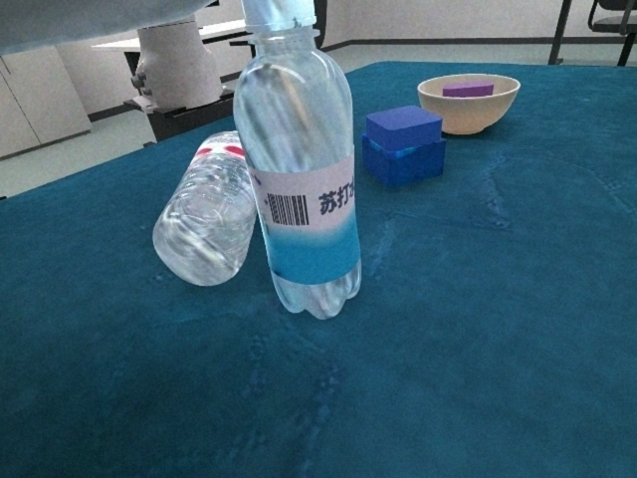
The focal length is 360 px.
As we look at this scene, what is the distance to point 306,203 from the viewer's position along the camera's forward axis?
6.85 inches

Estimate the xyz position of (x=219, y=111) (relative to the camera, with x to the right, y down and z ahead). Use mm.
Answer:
(-204, -264, 741)

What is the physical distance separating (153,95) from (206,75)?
0.355 feet

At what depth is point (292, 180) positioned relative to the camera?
16.7 cm

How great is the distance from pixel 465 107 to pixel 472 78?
113 mm

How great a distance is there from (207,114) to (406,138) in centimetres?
51.8

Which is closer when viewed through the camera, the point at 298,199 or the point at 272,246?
the point at 298,199

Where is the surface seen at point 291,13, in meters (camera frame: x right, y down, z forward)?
(-0.011, -0.088, 0.141)

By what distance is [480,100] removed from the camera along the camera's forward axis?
1.315 ft

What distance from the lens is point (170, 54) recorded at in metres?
0.659

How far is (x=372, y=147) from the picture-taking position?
0.368 m

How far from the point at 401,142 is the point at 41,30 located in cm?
32.1

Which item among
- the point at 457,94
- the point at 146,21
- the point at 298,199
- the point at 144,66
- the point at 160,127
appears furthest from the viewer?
the point at 160,127

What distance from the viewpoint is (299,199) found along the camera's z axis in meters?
0.173

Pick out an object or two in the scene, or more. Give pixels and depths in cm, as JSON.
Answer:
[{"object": "blue block", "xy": [414, 139], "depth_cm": 34.1}, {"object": "small clear water bottle", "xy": [294, 206], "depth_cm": 17.5}, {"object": "large clear bottle", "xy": [195, 231], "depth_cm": 22.9}]

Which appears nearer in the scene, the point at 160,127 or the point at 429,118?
the point at 429,118

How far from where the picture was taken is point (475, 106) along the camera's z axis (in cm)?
40.6

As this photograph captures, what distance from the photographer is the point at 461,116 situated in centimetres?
42.0
